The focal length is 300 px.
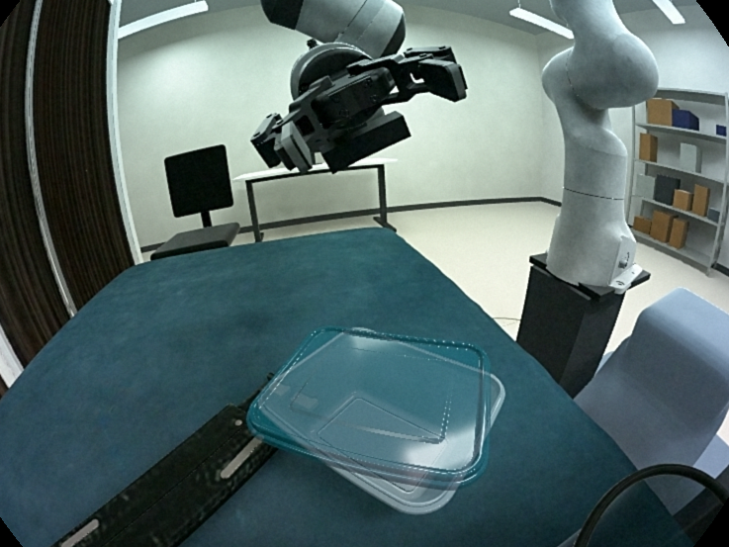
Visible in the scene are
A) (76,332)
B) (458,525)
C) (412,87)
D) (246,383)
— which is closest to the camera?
(458,525)

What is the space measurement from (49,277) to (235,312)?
48.9cm

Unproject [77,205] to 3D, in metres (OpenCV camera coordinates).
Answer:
(-0.763, -0.181, 0.519)

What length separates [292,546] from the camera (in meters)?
0.125

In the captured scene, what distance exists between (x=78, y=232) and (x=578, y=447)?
1.003 m

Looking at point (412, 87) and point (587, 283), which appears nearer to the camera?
point (412, 87)

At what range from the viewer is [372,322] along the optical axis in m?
0.359

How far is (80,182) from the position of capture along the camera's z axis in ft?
1.763

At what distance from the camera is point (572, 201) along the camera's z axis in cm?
37.5

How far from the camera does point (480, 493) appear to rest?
5.99 inches

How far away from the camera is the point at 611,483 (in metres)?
0.125

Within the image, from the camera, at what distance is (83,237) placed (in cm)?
54.1

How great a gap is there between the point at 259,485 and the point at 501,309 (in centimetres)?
164.5

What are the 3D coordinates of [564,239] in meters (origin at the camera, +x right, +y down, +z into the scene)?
(0.321, -0.053, 0.404)

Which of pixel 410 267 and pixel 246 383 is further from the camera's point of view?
pixel 410 267

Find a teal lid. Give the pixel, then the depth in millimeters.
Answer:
[425,399], 163 millimeters

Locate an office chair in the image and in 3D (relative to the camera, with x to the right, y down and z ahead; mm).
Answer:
(221, 241), at (-741, -163, 1418)

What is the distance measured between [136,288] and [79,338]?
0.629ft

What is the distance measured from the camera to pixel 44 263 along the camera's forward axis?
0.368m
